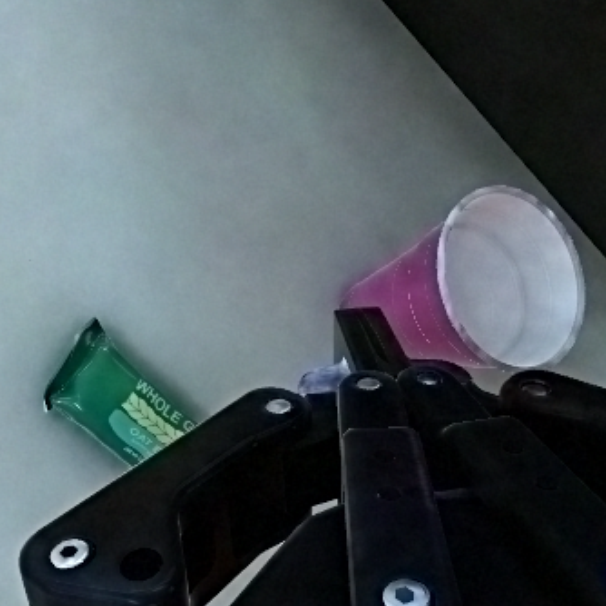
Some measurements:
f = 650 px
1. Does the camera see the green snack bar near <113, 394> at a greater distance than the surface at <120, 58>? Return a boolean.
False
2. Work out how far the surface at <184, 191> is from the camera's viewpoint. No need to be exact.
39 cm or so.
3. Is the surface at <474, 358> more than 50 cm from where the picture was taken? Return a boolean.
False
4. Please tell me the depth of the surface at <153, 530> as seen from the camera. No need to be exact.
Roughly 9 cm.
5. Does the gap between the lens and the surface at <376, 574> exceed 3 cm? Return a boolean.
True
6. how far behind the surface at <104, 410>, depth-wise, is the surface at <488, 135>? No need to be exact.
I'd say 21 cm.
